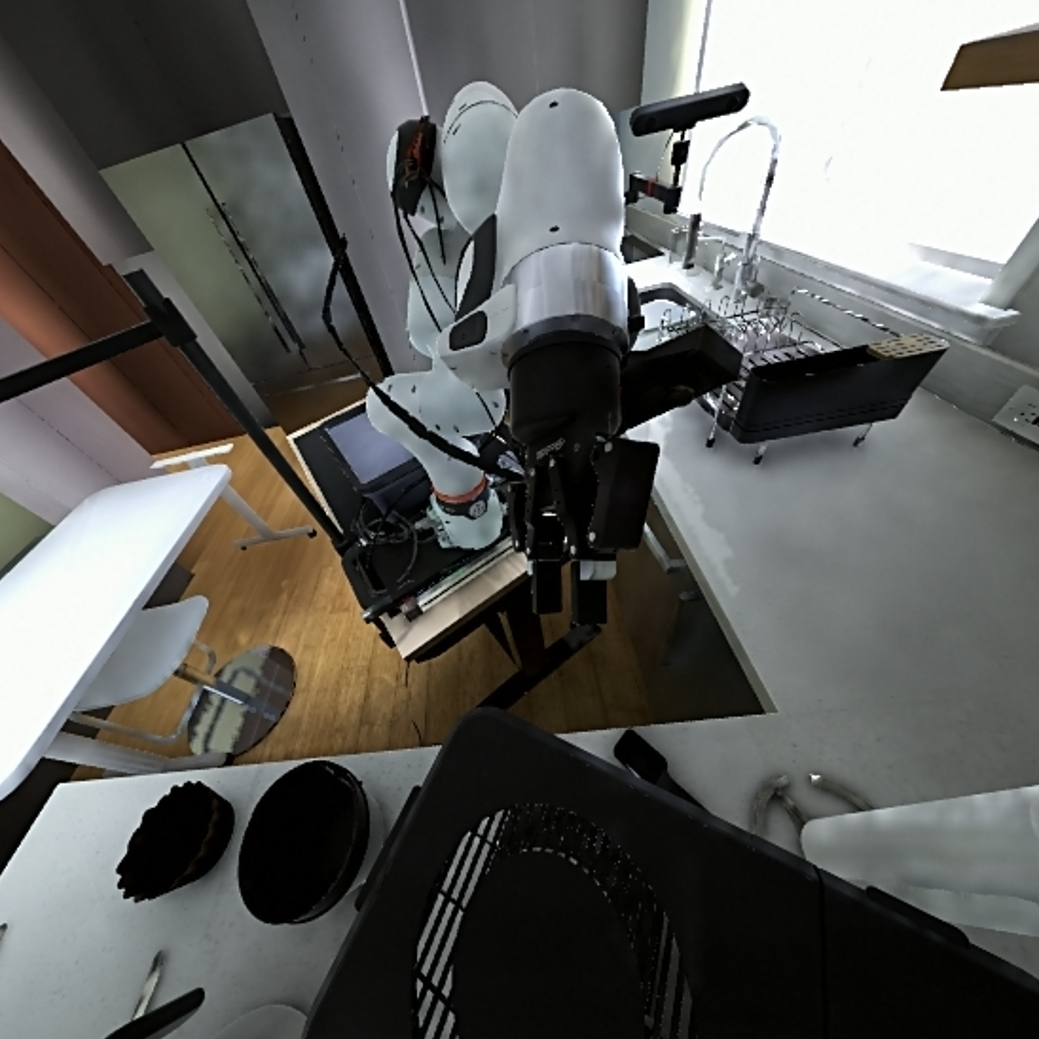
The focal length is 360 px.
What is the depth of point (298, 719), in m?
1.536
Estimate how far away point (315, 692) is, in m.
1.601
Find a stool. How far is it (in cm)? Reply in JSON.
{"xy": [236, 725], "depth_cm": 156.0}
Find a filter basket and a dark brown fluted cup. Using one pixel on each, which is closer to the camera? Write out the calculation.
Filter basket: pixel (285, 835), depth: about 45.5 cm
Dark brown fluted cup: pixel (203, 818), depth: about 52.7 cm
Depths: 45.5 < 52.7
Closer to the camera: filter basket
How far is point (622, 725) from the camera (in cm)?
128.4
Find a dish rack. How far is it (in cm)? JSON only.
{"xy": [761, 401], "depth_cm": 65.2}
